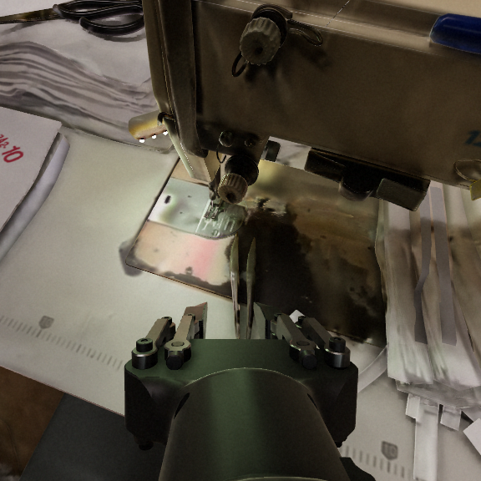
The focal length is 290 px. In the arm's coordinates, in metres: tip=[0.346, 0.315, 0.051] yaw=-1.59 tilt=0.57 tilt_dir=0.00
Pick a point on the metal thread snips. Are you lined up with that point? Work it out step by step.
Metal thread snips: at (236, 302)
Going straight down, the gripper lands at: (229, 317)
Offset right in the image ~ 0.006 m
Offset up in the image ~ 0.011 m
Image right, in the arm's axes = (cos(yaw), sin(yaw)) = (cos(-1.59), sin(-1.59)) = (-0.019, -1.000)
Image up, in the arm's axes = (-sin(yaw), cos(yaw)) = (1.000, -0.019)
Move = offset right * image right + offset up * image up = 0.006 * (-0.019, -1.000) + 0.011 * (1.000, -0.019) = (0.011, -0.006) m
New position = tip + move = (0.346, 0.315) + (0.011, -0.006) = (0.357, 0.309) m
Distance to move = sqrt(0.011**2 + (-0.006)**2) = 0.013 m
Lined up (within 0.02 m)? 0.013 < 0.02, so yes
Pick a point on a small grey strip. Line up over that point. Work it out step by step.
Small grey strip: at (438, 235)
Going straight down, the gripper lands at: (229, 317)
Offset right in the image ~ 0.183 m
Offset up in the image ~ 0.059 m
Image right, in the arm's axes = (cos(yaw), sin(yaw)) = (cos(-1.59), sin(-1.59)) = (-0.019, -1.000)
Image up, in the arm's axes = (-sin(yaw), cos(yaw)) = (1.000, -0.019)
Move = offset right * image right + offset up * image up = 0.183 * (-0.019, -1.000) + 0.059 * (1.000, -0.019) = (0.056, -0.184) m
New position = tip + move = (0.346, 0.315) + (0.056, -0.184) = (0.402, 0.131) m
Distance to move = sqrt(0.056**2 + (-0.184)**2) = 0.192 m
Lined up before moving (within 0.02 m)? 0.192 >= 0.02, so no
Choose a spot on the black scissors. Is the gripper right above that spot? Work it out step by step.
Black scissors: at (96, 15)
Going straight down, the gripper lands at: (229, 317)
Offset right in the image ~ -0.167 m
Offset up in the image ~ 0.373 m
Image right, in the arm's axes = (cos(yaw), sin(yaw)) = (cos(-1.59), sin(-1.59)) = (-0.019, -1.000)
Image up, in the arm's axes = (-sin(yaw), cos(yaw)) = (1.000, -0.019)
Move = offset right * image right + offset up * image up = -0.167 * (-0.019, -1.000) + 0.373 * (1.000, -0.019) = (0.376, 0.160) m
New position = tip + move = (0.346, 0.315) + (0.376, 0.160) = (0.722, 0.475) m
Distance to move = sqrt(0.376**2 + 0.160**2) = 0.409 m
Lined up (within 0.02 m)? 0.409 >= 0.02, so no
